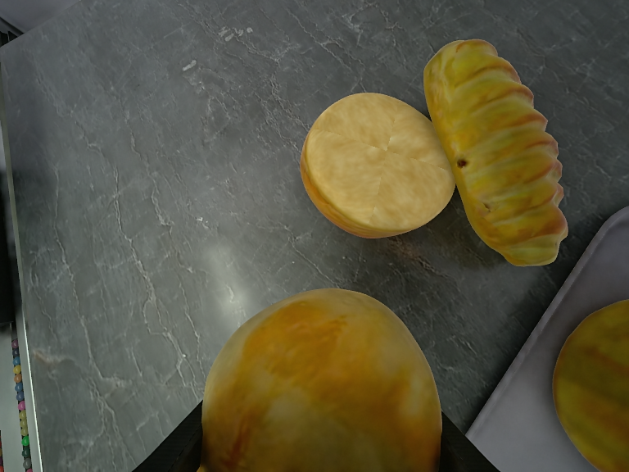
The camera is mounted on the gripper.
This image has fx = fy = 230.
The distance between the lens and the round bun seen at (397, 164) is 13.6 cm.
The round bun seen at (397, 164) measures 8.7 cm across.
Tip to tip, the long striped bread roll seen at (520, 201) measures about 13.2 cm.
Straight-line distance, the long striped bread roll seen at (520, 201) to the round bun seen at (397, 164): 6.3 cm.
